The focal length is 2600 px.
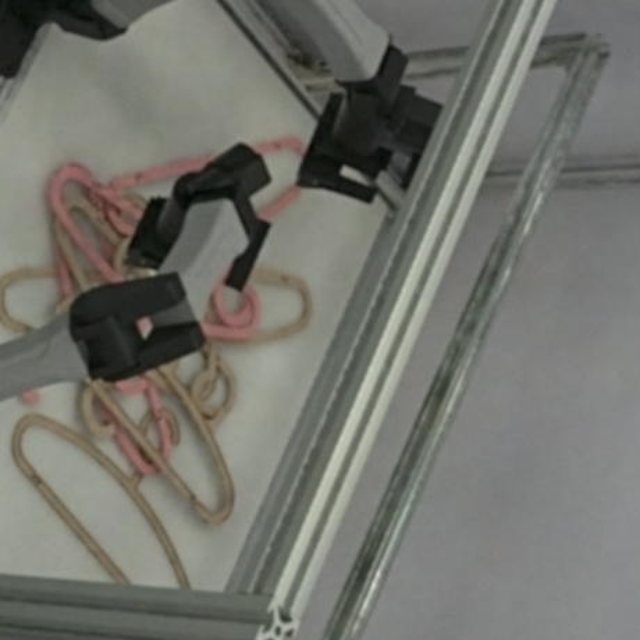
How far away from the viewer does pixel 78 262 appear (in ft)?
10.72

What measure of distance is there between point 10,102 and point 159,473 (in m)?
0.54

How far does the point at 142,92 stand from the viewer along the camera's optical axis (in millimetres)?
3363

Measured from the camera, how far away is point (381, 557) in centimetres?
291.9

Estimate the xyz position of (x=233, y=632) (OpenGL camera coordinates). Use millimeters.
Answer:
(-67, -239, -1990)

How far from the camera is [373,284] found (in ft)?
7.04

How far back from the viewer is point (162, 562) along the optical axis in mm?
3394

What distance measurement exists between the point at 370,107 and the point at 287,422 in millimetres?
693

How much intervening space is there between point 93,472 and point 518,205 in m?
0.64

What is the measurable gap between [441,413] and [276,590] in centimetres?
103.6

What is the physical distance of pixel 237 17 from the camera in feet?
11.49

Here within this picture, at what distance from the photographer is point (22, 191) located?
125.56 inches

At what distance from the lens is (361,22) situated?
9.748 ft

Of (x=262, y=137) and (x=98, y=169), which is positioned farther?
(x=262, y=137)

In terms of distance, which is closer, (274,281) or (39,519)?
(39,519)

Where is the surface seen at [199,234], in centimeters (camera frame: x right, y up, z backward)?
(-13.5, 9.6, -291.1)

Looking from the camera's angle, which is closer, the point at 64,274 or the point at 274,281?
the point at 64,274

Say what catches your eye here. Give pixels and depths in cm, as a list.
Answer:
- beige hanger [291,329]: 359.6 cm
- pink hanger [127,209]: 330.7 cm
